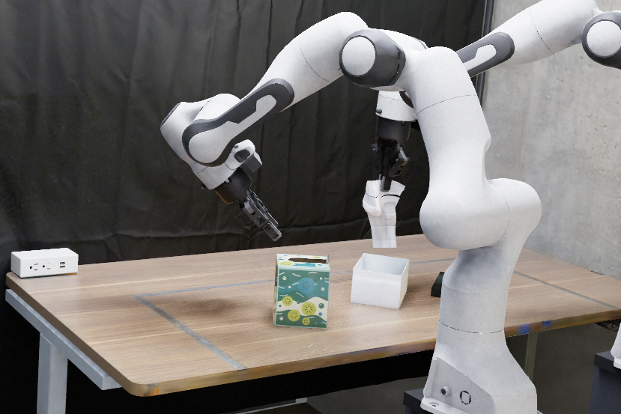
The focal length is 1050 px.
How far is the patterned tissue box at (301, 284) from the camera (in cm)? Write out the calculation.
True size ≈ 16.1 cm
Edges: (299, 327), (303, 255)
Size in pixels = √((303 - 299)² + (327 - 255)²) = 72 px
Distance from the camera = focal length · true size / size in pixels = 1050 · 16.1 / 72 = 234.8 cm
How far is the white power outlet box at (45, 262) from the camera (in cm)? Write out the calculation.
True size ≈ 15.4 cm
Edges: (11, 266), (77, 260)
Size in pixels = √((77 - 11)² + (266 - 260)²) = 66 px
Distance from the camera = focal length · true size / size in pixels = 1050 · 15.4 / 66 = 245.0 cm
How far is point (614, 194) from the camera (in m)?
2.77
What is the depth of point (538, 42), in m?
2.12
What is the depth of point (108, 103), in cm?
251.9
